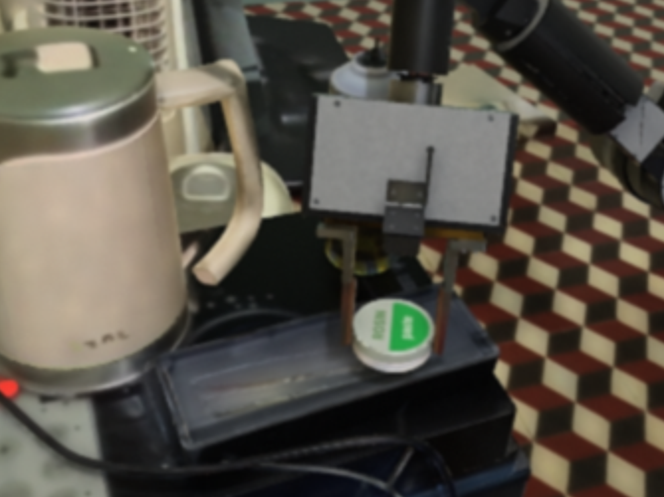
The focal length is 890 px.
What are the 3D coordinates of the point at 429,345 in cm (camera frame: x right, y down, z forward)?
(6.9, 6.9, 63.7)

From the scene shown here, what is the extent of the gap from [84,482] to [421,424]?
0.241 metres

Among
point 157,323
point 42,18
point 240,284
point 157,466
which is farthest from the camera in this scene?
point 42,18

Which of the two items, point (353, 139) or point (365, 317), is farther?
point (365, 317)

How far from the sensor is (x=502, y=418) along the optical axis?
2.252ft

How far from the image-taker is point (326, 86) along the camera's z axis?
2.273 meters

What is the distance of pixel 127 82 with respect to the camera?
59.8 cm

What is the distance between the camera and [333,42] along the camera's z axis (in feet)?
8.125

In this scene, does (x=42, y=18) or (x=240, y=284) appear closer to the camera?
(x=240, y=284)

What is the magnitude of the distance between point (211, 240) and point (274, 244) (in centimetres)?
5.9

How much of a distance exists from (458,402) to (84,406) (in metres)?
0.282

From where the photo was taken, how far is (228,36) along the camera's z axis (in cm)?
202.9

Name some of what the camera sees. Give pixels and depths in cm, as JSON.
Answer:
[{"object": "cream electric kettle", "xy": [78, 220], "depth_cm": 60.8}, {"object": "flux tin", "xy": [403, 339], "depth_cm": 63.8}]

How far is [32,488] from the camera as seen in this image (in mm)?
633

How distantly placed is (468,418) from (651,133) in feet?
0.899

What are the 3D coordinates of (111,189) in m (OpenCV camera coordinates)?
(-0.146, -0.040, 0.608)

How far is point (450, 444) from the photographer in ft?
2.240

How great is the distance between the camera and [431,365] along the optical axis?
69.9 cm
